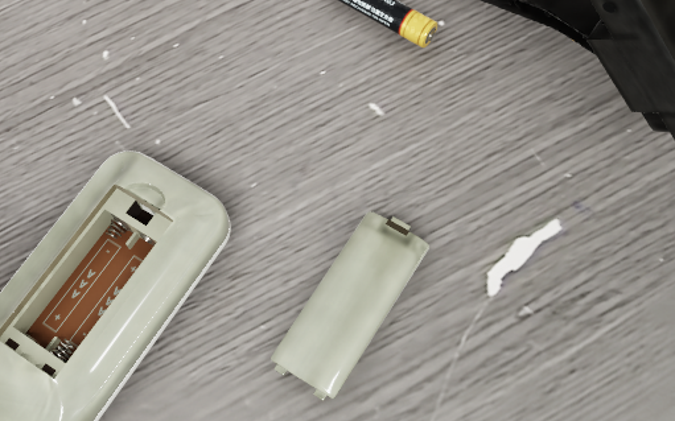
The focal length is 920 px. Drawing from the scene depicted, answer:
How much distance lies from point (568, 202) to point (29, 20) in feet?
0.69

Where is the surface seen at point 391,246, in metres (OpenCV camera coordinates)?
(0.018, 0.012, 0.299)

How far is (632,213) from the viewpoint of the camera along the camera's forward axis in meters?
0.31

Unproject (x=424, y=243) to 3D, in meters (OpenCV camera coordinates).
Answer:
(0.028, 0.011, 0.300)

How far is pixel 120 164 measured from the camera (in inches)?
11.92

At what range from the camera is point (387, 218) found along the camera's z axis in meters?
0.31

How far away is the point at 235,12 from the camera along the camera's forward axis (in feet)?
1.13

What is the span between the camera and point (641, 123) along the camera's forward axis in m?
0.32

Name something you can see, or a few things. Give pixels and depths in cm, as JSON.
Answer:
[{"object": "remote control", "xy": [45, 371], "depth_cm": 27.4}]

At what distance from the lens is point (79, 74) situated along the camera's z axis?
33.6 centimetres

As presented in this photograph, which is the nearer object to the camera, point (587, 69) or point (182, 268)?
point (182, 268)

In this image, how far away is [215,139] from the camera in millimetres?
323

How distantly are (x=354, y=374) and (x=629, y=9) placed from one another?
142 millimetres

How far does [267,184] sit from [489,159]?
77 millimetres

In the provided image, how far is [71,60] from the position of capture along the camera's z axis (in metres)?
0.34

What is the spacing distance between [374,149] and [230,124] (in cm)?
5.2
